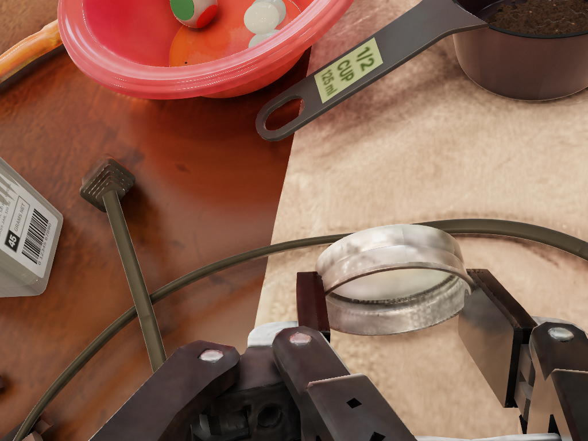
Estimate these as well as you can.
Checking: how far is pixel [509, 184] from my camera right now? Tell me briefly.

About 0.226 m.

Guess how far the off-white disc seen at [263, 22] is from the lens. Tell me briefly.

Depth: 0.280 m.

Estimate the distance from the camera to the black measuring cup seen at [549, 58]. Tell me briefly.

About 0.212 m.

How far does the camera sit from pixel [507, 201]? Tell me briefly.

It's 0.223 m away.

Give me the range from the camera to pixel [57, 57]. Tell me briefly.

It's 0.324 m away.

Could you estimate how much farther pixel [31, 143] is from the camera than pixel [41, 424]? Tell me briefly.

0.087 m farther.

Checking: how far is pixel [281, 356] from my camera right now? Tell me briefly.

About 0.116 m from the camera.

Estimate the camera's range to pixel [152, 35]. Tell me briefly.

0.302 m or so.

